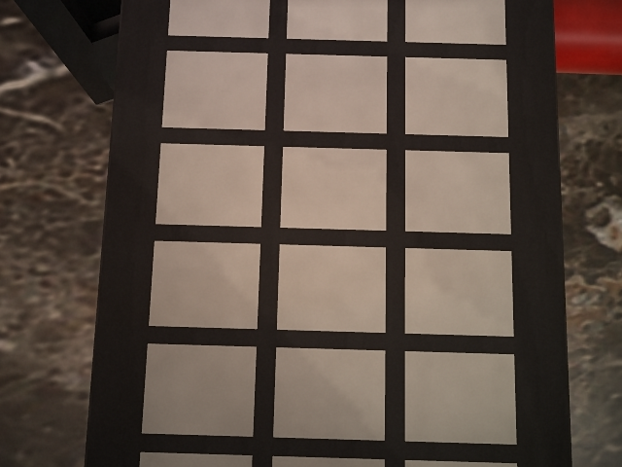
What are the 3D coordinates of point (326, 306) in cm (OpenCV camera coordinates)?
(0.2, 0.7, 8.5)

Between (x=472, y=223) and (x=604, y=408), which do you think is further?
(x=604, y=408)

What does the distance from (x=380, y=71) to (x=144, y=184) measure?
2.8 centimetres

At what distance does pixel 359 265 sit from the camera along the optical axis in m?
0.09

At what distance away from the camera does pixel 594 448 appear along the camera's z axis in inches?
8.80

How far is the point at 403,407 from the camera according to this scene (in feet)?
0.27

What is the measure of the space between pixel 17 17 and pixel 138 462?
177 millimetres

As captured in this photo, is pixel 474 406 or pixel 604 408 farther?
pixel 604 408

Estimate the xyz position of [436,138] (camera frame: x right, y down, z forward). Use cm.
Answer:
(1.3, -1.0, 8.9)

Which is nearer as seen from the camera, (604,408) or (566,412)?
(566,412)

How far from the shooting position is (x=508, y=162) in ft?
0.29

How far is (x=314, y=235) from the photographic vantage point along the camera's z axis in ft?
0.28

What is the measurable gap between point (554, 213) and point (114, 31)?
0.12m

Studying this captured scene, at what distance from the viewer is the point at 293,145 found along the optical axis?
0.09 metres

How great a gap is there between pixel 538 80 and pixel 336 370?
3.8 cm

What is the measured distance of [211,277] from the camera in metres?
0.09

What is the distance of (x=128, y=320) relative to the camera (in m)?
0.08

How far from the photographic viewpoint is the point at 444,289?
0.09 metres

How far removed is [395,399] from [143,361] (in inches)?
1.00

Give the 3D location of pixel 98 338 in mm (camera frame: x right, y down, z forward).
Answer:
(-21, 11, 84)

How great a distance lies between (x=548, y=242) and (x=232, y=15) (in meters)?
0.04
